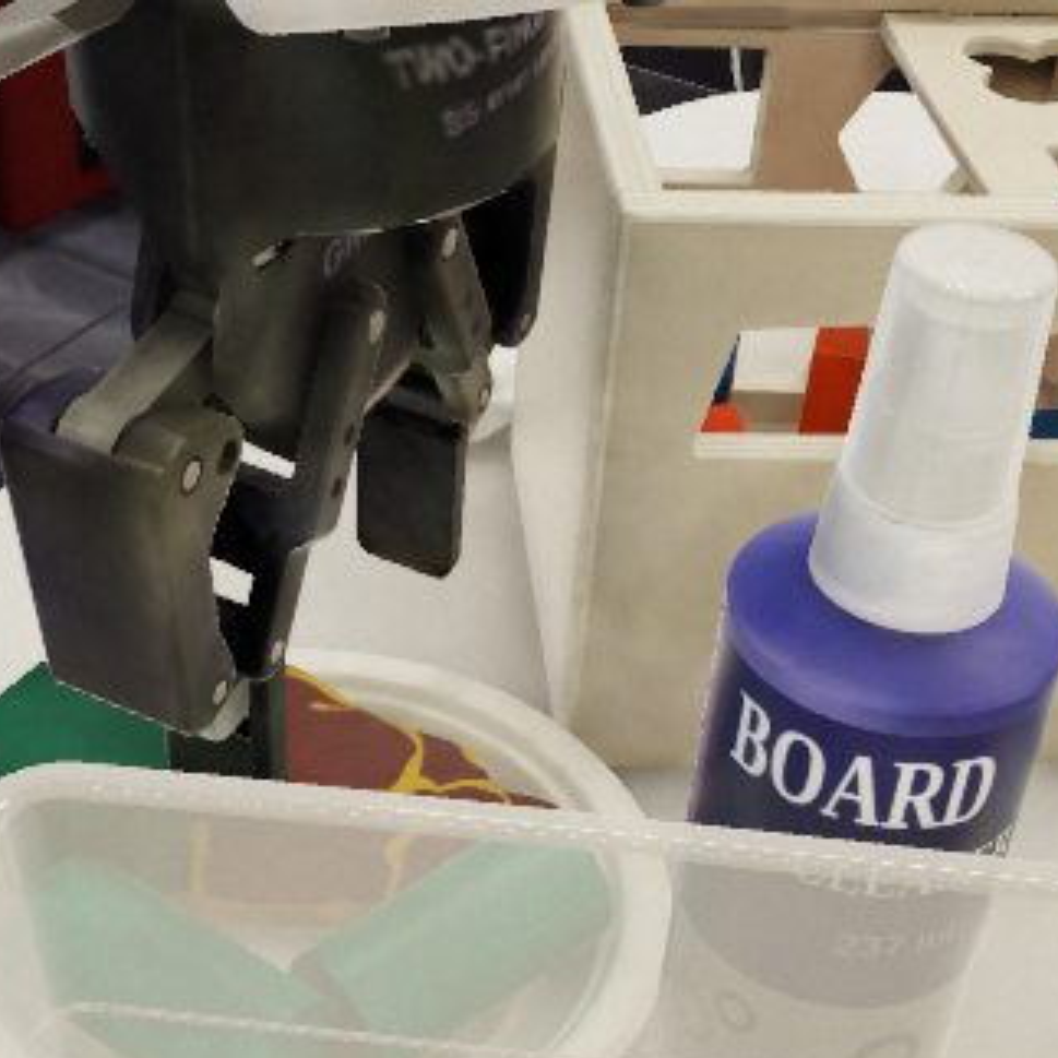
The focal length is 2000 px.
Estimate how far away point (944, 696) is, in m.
0.276
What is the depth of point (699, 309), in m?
0.391
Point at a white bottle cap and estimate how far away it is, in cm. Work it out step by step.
Location: (948, 581)
Edges: (816, 533), (1008, 569)
Size in pixels = √((1008 - 816)² + (569 - 533)²) = 195 px
True size ≈ 2.7 cm
Depth = focal length · true size / size in pixels = 2000 · 2.7 / 195 = 27.7 cm
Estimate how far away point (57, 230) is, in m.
2.239
